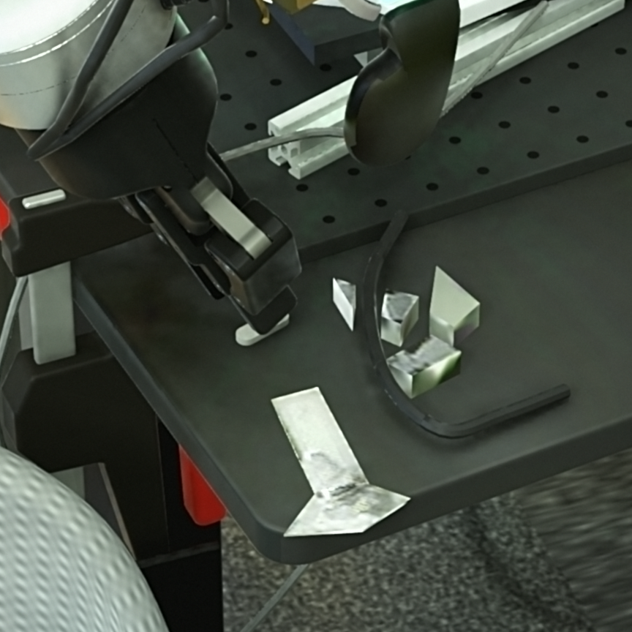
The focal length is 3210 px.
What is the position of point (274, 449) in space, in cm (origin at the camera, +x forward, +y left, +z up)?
(127.4, 1.6, -5.3)

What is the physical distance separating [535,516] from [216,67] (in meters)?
1.001

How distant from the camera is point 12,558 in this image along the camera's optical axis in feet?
4.198

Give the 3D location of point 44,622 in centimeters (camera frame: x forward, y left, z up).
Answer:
(129.8, 11.0, -12.4)

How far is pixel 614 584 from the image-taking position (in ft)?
7.697

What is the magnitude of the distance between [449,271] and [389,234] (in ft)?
0.100

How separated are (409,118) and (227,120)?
115 mm

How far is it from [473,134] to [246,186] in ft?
0.352

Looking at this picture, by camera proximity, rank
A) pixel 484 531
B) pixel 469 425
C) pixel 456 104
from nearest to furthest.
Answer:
pixel 469 425
pixel 456 104
pixel 484 531

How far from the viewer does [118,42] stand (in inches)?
44.98

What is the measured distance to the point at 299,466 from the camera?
1.266 meters

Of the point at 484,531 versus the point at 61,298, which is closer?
the point at 61,298

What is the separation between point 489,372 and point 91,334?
192mm

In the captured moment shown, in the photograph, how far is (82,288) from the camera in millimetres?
1358

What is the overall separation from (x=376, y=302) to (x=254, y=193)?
0.082 meters

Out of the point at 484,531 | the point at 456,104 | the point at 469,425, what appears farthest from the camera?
the point at 484,531

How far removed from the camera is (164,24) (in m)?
1.162

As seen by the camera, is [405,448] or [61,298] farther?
[61,298]

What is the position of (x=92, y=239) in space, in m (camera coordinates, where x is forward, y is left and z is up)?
(1.347, 0.094, 0.032)

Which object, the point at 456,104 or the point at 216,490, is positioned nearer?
the point at 216,490

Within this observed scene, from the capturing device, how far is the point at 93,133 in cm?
117.7

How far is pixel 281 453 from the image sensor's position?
127.2 centimetres

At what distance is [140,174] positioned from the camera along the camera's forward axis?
3.933 ft
